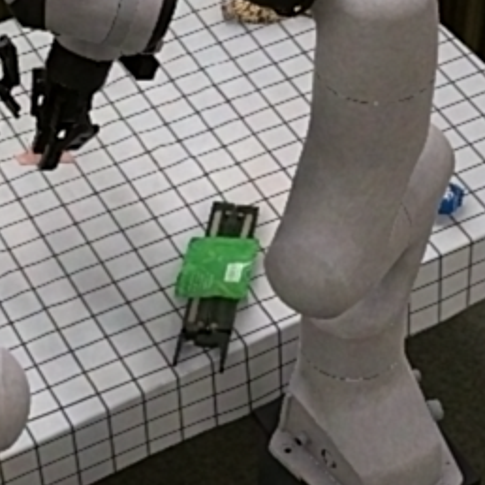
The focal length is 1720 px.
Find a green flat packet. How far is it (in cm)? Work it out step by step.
Location: (194, 279)
Endpoints: (182, 267), (251, 267)
Size in the image = 251 - 182 = 69 px
Real size ≈ 8.3 cm
Distance = focal length * real size / size in the image = 1720 * 8.3 / 69 = 206.9 cm
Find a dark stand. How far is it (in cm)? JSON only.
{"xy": [203, 326], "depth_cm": 203.4}
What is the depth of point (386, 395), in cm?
182.0
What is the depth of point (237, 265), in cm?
208.8
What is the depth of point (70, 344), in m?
2.05
